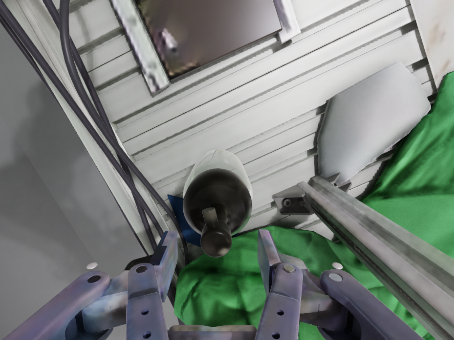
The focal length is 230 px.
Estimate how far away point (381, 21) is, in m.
0.27
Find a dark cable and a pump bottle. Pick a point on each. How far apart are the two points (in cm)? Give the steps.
Dark cable: at (65, 10), depth ~ 16.7 cm
Pump bottle: at (213, 211), depth ~ 14.0 cm
Offset across the image ~ 17.4 cm
Depth offset = 16.7 - 14.0 = 2.7 cm
Straight-line distance = sqrt(offset across the image**2 + depth offset**2) = sqrt(17.4**2 + 2.7**2) = 17.6 cm
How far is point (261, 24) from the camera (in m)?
0.26
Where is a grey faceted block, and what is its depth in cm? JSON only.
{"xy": [380, 115], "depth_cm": 26.8}
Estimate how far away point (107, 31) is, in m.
0.27
